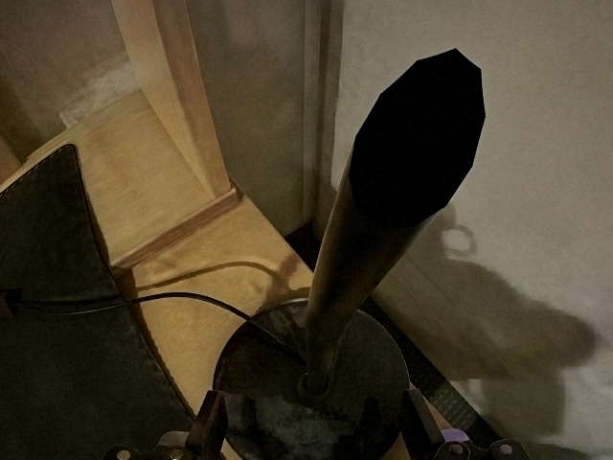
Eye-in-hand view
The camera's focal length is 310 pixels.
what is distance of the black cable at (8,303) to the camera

Somewhere near 16cm.

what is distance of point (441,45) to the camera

Somewhere near 35cm.

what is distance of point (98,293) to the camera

Somewhere near 19cm.

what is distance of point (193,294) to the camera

Somewhere near 16cm.

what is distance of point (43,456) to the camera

Somewhere near 13cm.

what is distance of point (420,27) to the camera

Somewhere near 35cm.

